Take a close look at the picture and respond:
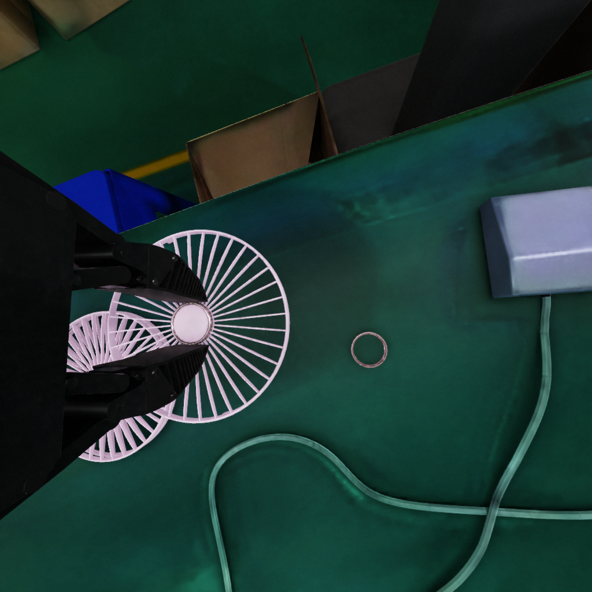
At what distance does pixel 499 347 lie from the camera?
0.209m

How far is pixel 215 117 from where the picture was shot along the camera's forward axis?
43.63 inches

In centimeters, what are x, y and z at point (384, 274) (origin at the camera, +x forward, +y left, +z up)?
(22.6, -8.1, 1.9)

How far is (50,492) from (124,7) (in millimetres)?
2002

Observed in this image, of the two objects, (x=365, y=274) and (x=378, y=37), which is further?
(x=378, y=37)

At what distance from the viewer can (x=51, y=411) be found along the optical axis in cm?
6.4

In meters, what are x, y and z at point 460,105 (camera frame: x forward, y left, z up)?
(0.481, -0.322, 0.373)

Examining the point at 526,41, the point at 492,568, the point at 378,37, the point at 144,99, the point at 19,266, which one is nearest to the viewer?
the point at 19,266

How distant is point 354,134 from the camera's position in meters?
0.765

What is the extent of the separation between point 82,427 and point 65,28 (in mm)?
2058

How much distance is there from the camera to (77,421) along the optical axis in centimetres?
9.3

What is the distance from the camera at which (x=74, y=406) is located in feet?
0.313

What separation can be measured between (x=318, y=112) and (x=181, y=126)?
80.3cm

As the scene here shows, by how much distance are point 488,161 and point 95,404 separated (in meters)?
0.328

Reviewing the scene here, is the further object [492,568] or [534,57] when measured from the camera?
[534,57]

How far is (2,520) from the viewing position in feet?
0.836

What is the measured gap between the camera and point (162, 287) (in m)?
0.132

